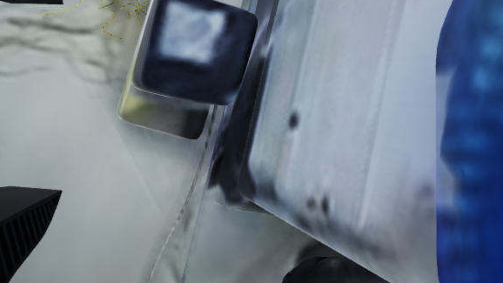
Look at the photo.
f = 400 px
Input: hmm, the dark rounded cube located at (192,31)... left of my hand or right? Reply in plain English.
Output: My answer: right.
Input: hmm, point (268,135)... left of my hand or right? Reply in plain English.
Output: My answer: right.
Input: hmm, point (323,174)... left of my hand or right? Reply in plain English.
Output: My answer: right.
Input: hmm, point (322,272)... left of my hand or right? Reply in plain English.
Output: My answer: right.
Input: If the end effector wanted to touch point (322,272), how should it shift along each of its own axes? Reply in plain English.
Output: The hand-frame displacement from the fingertips to point (322,272) is 14.0 cm to the right, 13.5 cm down and 15.4 cm forward.
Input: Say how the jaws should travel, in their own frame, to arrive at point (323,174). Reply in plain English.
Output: Move 12.4 cm to the right, 3.7 cm down and 3.2 cm forward.
